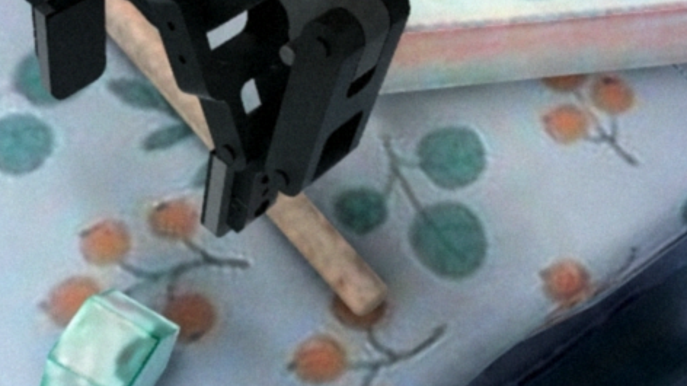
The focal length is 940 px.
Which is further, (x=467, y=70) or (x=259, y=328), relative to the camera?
(x=467, y=70)

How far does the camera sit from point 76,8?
284 mm

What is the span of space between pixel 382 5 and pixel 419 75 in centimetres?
21.6

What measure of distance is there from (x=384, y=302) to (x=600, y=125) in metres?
0.136

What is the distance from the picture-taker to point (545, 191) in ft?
1.384

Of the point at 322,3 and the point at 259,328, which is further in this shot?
the point at 259,328

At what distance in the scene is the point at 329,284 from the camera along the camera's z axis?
384mm

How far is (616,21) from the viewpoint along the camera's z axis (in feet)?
1.337

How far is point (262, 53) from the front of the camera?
242 millimetres

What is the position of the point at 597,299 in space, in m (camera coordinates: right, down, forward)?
(0.112, 0.047, 0.419)

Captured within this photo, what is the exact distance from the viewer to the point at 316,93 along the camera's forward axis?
0.695 ft

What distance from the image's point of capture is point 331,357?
380 mm

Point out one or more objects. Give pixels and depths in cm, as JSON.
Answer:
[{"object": "product box", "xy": [488, 58], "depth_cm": 41.8}, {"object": "wooden drumstick", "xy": [355, 281], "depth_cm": 37.6}]

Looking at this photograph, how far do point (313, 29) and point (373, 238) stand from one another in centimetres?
21.0

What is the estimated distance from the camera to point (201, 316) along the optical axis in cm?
38.0

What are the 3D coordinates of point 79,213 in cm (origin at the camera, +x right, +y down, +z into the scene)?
(-11.1, 0.9, 39.0)

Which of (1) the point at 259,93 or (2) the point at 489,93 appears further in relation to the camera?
(2) the point at 489,93

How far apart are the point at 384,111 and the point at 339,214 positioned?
56 millimetres
